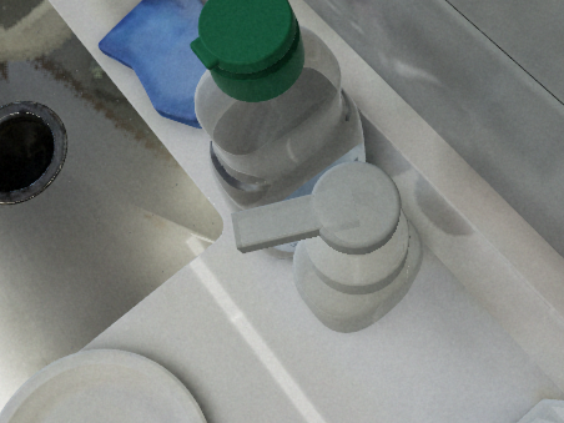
Prompt: What is the depth value of the spot at pixel column 484, row 222 in mm?
Response: I'd estimate 286 mm.

Prompt: Say the depth of the spot at pixel column 31, row 328. I need it in mm.
Response: 588 mm from the camera.

Prompt: What's the straight distance from the spot at pixel column 26, row 297 over to the spot at pixel column 484, row 222 in mm?
Response: Looks like 474 mm.

Prompt: Estimate the camera's range to the spot at pixel column 104, row 190. I need it in mm.
Response: Approximately 619 mm.

Prompt: Does the gap between the lens and the spot at pixel column 251, row 292 exceed 700 mm? Yes or no?
Response: no

